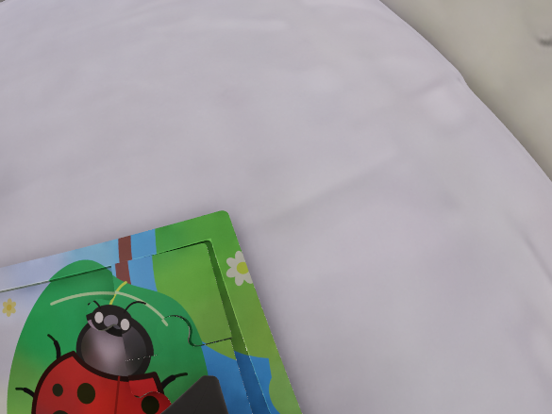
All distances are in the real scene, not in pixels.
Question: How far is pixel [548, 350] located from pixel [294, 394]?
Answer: Around 12.8 cm

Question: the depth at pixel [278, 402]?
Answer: Around 11.9 cm

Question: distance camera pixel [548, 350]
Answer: Around 13.4 cm

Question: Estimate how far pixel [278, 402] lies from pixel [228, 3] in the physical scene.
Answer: Around 26.5 cm

